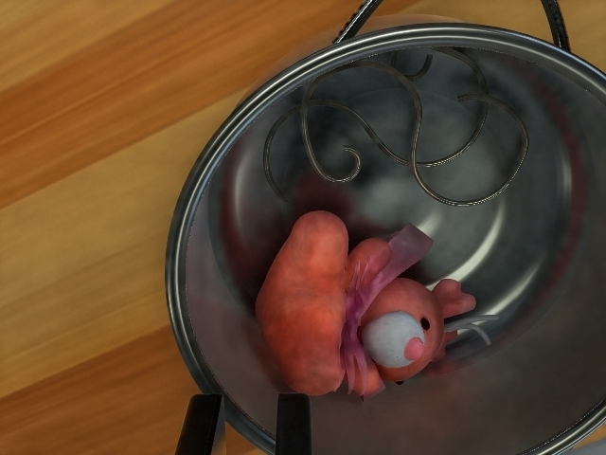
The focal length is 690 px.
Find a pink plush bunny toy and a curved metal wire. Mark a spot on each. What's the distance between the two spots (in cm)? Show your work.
Pink plush bunny toy: at (326, 317), depth ~ 19.2 cm
Curved metal wire: at (329, 177), depth ~ 20.8 cm
Offset across the image ~ 4.0 cm
Depth offset = 20.8 - 19.2 = 1.6 cm
Straight-line distance = sqrt(offset across the image**2 + depth offset**2) = sqrt(4.0**2 + 1.6**2) = 4.3 cm
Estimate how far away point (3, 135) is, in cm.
21.1
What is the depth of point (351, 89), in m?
0.202
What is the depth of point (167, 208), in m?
0.220
